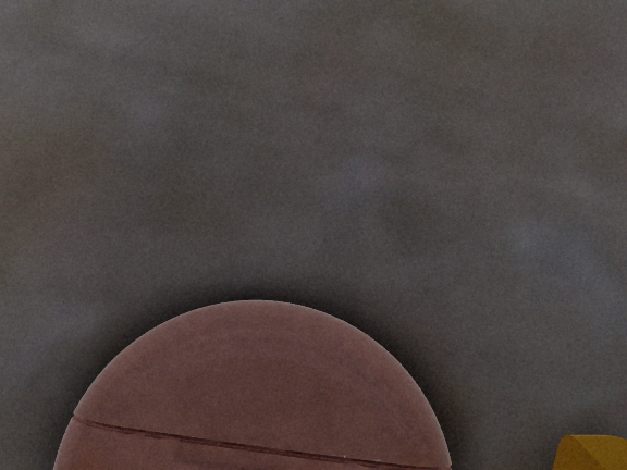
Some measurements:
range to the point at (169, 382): 9.6 centimeters
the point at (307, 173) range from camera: 12.1 centimeters
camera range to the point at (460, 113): 12.4 centimeters
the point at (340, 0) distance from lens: 12.4 centimeters
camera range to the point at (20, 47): 12.1 centimeters
